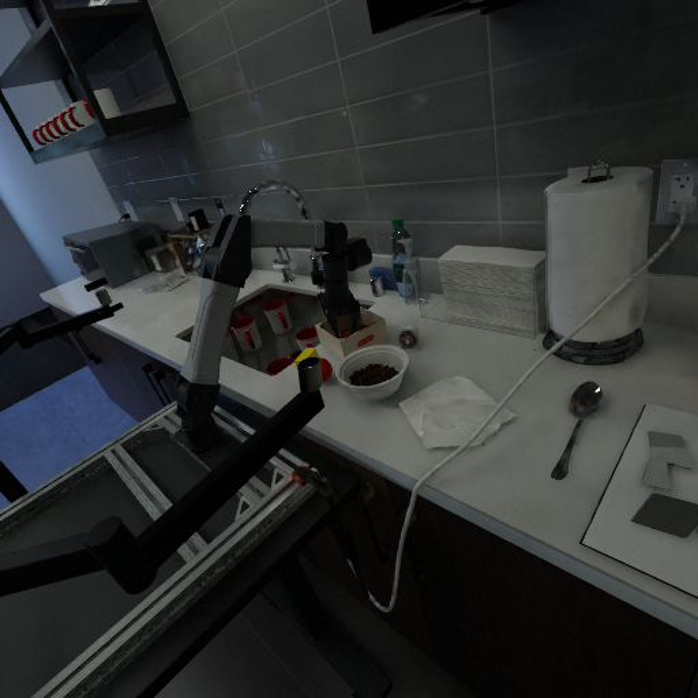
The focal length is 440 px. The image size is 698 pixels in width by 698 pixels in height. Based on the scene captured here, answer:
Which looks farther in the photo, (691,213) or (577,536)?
(691,213)

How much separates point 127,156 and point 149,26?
2.657ft

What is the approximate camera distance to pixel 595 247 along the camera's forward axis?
0.73 m

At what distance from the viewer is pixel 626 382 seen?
0.77 m

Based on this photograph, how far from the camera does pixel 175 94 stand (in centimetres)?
159.0

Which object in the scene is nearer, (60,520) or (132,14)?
(60,520)

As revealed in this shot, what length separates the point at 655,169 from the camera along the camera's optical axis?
2.539 ft

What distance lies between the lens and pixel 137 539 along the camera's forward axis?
38.4 cm

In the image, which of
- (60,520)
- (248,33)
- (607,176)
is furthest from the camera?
(248,33)

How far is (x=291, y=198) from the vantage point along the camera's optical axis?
1.49 m

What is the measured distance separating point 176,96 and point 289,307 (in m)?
0.86

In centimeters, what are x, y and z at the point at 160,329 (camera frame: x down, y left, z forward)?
(-6.9, 66.3, 153.2)

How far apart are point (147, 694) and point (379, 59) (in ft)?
4.12

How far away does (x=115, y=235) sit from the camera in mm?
2093

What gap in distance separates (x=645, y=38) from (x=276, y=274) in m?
1.31

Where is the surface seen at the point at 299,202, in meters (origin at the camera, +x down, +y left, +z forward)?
(-0.454, 0.154, 1.352)

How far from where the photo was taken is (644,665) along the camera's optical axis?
22.37 inches
